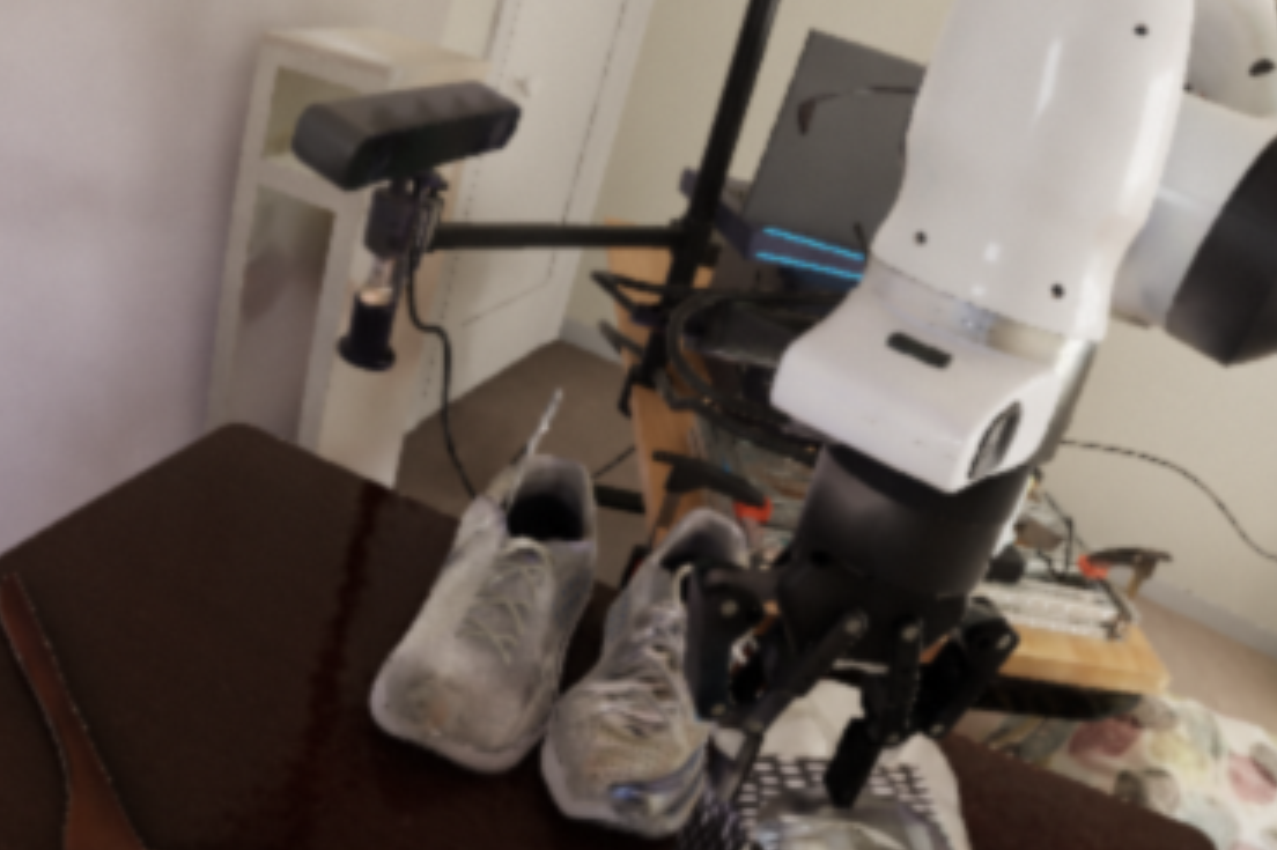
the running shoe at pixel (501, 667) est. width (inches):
4
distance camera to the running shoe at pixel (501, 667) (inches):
24
